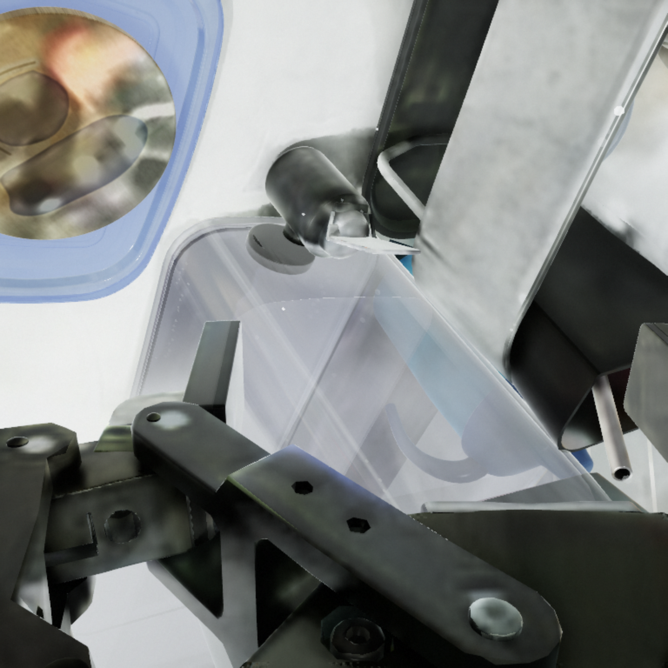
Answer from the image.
[request] Along the viewing direction, how far away is the steel straw located at column 620, row 458? Use millimeters. Tell me briefly.
[reply] Depth: 232 mm.
[request] Is the gap between the camera and the point at column 293, row 553 smaller than 40 mm? True or false?
[reply] False.
[request] Estimate the true distance between the steel straw located at column 620, row 458 and the point at column 281, row 16. Use millimeters. Tell me briefly.
[reply] Straight line: 211 mm.
[request] Estimate the true distance between the point at column 140, row 327 and the point at column 404, row 92. Use millimeters. Tell me briefly.
[reply] Roughly 172 mm in a straight line.
[request] Hey, which is nearer the camera, the point at column 281, row 16 or the point at column 404, row 92? Tell me briefly.
[reply] The point at column 281, row 16, it seems.
